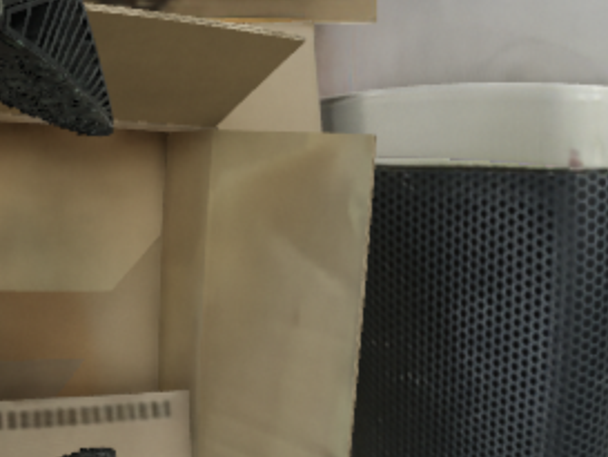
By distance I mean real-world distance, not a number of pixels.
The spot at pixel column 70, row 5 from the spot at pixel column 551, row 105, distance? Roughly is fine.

11 inches

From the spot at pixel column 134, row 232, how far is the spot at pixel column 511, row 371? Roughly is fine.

10 inches

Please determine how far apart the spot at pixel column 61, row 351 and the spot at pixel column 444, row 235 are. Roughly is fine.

10 inches

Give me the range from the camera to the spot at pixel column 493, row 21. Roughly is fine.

20 inches

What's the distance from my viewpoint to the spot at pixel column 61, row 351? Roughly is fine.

15 inches

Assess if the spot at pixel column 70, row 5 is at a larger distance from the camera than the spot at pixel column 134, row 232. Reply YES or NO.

NO

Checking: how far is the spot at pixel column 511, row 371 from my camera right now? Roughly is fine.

15 inches

